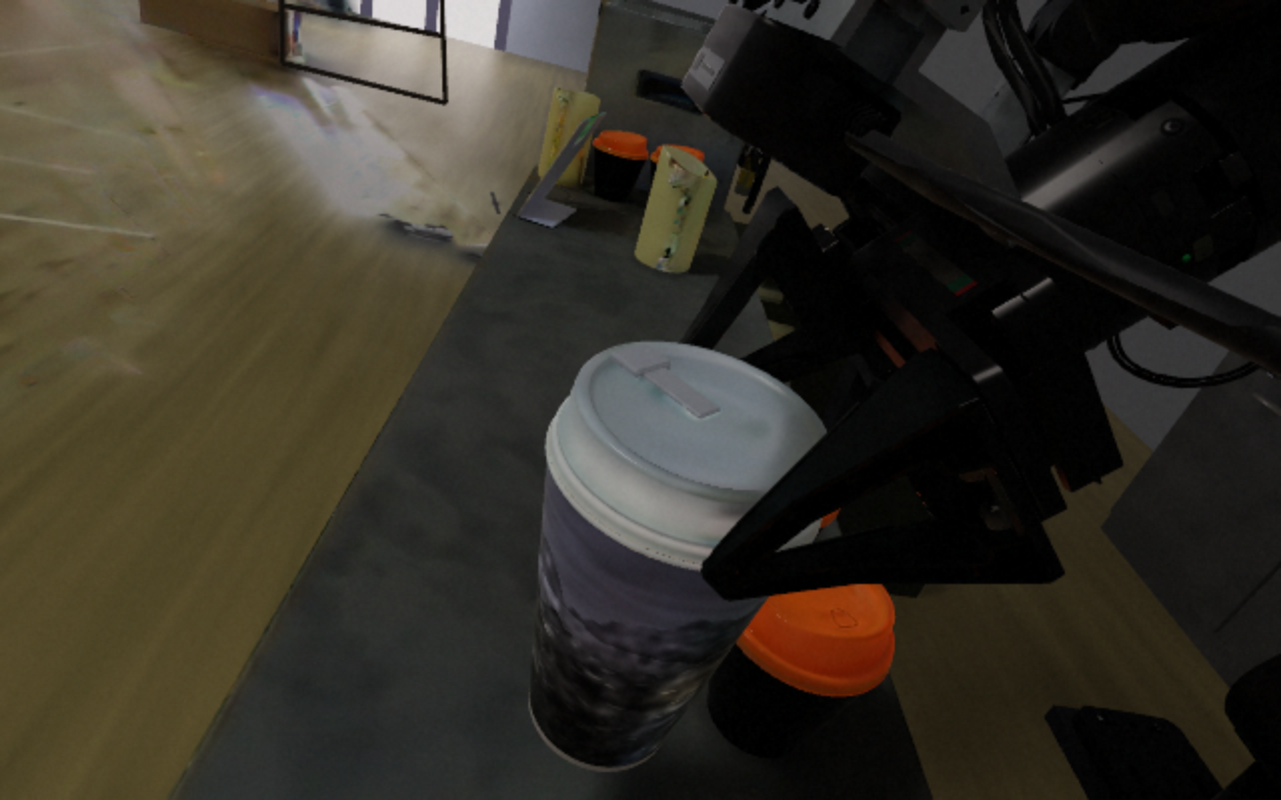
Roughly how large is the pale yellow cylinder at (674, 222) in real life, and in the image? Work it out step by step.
Real size: about 15.4 cm
Edge pixels: (662, 269), (692, 154)
Apparent size = sqrt((692 - 662)^2 + (269 - 154)^2) = 119 px
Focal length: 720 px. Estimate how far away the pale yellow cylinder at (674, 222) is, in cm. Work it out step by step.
Depth = focal length * real size / apparent size = 720 * 15.4 / 119 = 93.2 cm
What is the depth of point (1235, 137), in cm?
16.5
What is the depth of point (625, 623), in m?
0.208
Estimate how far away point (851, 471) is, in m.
0.157
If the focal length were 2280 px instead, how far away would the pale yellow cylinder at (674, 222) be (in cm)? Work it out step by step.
Depth = focal length * real size / apparent size = 2280 * 15.4 / 119 = 295.1 cm
